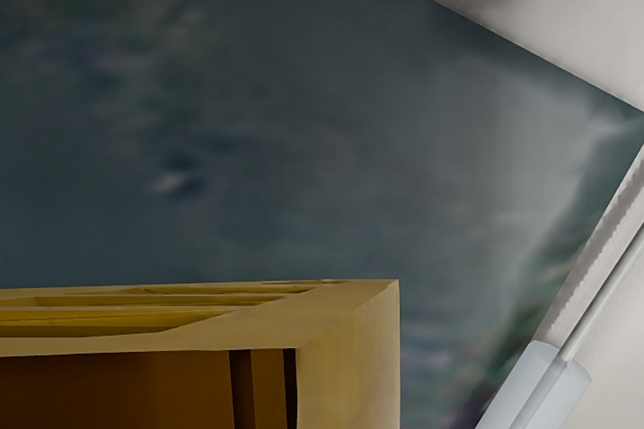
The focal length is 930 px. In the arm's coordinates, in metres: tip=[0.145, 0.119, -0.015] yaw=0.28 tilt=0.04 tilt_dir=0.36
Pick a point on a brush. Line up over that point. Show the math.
Brush: at (548, 390)
Going straight down, the gripper lands at: (466, 184)
Offset right in the picture ≈ 0.011 m
Offset up in the picture ≈ -0.026 m
Picture right, in the arm's axes = (cos(yaw), sin(yaw)) = (cos(0.28), sin(0.28)) = (0.961, 0.276)
Picture up, in the arm's axes = (-sin(yaw), cos(yaw)) = (-0.276, 0.961)
Move = offset right × picture right + offset up × picture up = 0.011 × (0.961, 0.276) + (-0.026) × (-0.276, 0.961) = (0.018, -0.022) m
Goal = tip + move = (0.145, 0.119) + (0.018, -0.022) = (0.163, 0.097) m
Distance to move = √(0.018² + (-0.022)²) = 0.028 m
Lined up before moving (within 0.02 m)? 0.028 ≥ 0.02, so no
